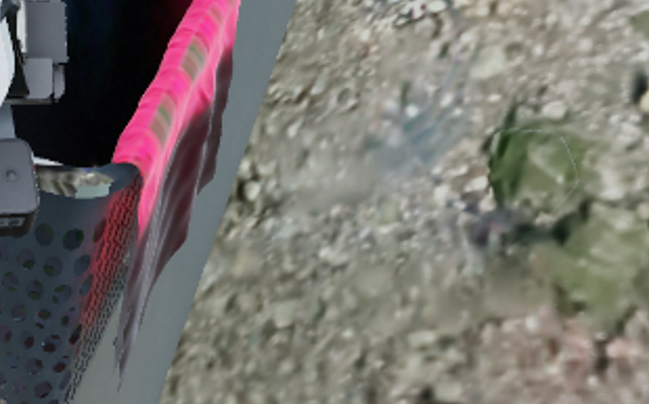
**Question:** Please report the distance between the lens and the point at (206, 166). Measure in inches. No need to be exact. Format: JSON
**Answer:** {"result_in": 49}

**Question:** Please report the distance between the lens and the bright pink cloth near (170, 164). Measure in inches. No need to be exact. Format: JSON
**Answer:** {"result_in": 43}

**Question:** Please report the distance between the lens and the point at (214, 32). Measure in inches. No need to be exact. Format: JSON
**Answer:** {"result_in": 42}

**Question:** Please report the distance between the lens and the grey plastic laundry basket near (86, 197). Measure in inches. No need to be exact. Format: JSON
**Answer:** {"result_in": 36}

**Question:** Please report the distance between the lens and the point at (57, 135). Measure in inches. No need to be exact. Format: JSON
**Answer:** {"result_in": 50}

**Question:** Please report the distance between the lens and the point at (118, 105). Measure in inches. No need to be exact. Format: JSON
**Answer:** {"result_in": 49}

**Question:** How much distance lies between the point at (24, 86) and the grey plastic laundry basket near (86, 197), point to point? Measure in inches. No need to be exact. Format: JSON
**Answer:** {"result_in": 12}

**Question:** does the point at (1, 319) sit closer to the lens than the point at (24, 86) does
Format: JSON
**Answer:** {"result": false}

